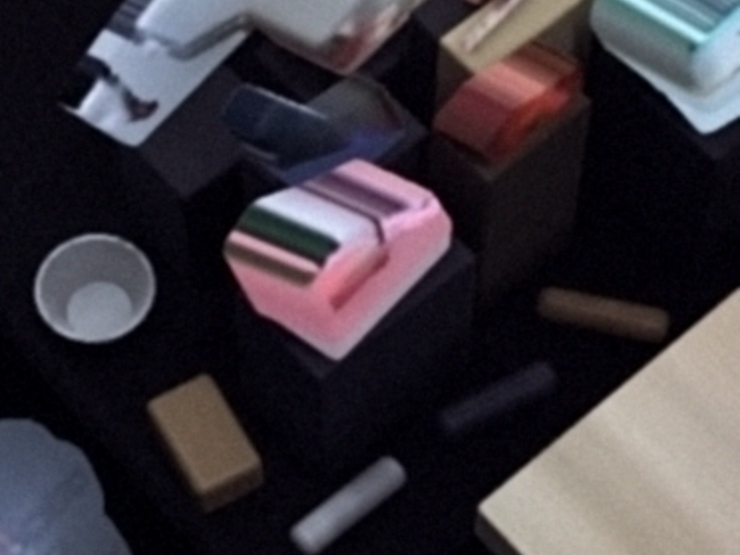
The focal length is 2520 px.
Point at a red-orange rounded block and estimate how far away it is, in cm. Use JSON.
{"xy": [506, 96], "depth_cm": 157.0}
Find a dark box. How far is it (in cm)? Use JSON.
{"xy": [299, 398], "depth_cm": 163.3}
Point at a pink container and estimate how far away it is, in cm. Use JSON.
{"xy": [345, 241], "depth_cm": 149.3}
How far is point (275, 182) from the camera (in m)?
1.635
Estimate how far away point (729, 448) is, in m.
1.388
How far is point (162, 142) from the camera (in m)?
1.697
